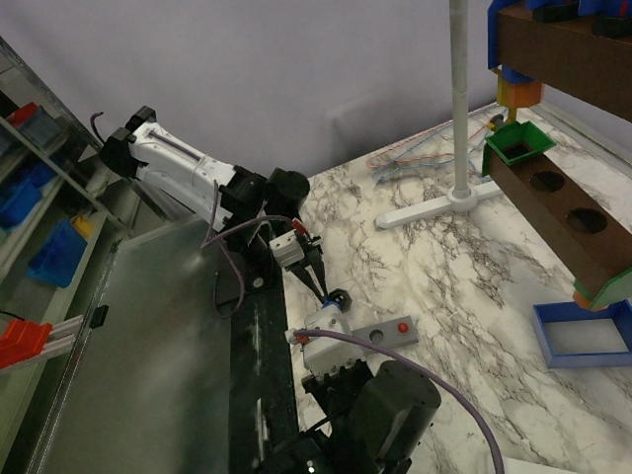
Q1. Which object lies further away from the lens, the point at (176, 68) or the orange octagonal tube located at (534, 92)?
A1. the point at (176, 68)

Q2. Which object lies further away from the lens, the point at (151, 347) or the green-ended gutter located at (553, 209)?
A2. the point at (151, 347)

Q3. Which object lies further away from the lens, the point at (425, 134) or the point at (418, 337)?
A3. the point at (425, 134)

Q4. Which object lies further away from the lens, the point at (583, 355) or the point at (444, 150)?
A4. the point at (444, 150)

Q5. In three-dimensional space, how far apart are the orange octagonal tube located at (534, 92) and the green-ended gutter located at (553, 209), in cm?
A5. 13.1 centimetres

Q6. Tell me the distance between the camera and the point at (359, 298). [cm]
A6. 64.6 centimetres

